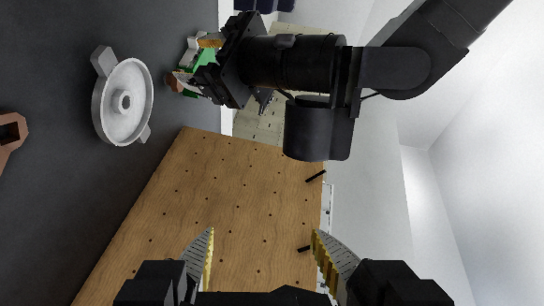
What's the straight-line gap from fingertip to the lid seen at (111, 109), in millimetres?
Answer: 275 mm
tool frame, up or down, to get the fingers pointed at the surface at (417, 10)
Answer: up
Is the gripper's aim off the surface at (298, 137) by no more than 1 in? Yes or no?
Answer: no
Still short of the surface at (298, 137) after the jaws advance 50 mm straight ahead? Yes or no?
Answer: yes
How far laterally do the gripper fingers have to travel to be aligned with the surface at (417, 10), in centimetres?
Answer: right: 13.2 cm
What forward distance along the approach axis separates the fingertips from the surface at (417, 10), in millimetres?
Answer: 90 mm
